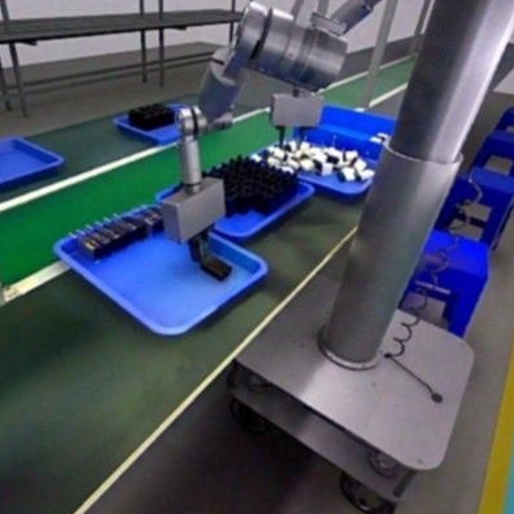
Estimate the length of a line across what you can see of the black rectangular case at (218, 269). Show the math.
Physical size ≈ 6.4 cm
Edges: (203, 260), (228, 275)
Size in the image = √((228 − 203)² + (275 − 260)²) = 29 px
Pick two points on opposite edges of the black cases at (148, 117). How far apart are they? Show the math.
Physical size ≈ 19.6 cm
Edges: (129, 122), (174, 112)
Size in the image = √((174 − 129)² + (122 − 112)²) = 46 px
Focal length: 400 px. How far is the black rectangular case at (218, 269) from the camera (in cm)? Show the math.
Distance from the camera = focal length × physical size ÷ size in the image = 400 × 6.4 ÷ 29 = 88.3 cm
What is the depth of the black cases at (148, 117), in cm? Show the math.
Distance from the camera = focal length × physical size ÷ size in the image = 400 × 19.6 ÷ 46 = 170.4 cm
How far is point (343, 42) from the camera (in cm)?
52.0
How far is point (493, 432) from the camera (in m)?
1.466
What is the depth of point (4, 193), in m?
1.147
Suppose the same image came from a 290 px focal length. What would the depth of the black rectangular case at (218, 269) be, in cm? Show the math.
Distance from the camera = focal length × physical size ÷ size in the image = 290 × 6.4 ÷ 29 = 64.0 cm
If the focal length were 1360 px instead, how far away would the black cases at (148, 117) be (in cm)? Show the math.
Distance from the camera = focal length × physical size ÷ size in the image = 1360 × 19.6 ÷ 46 = 579.5 cm
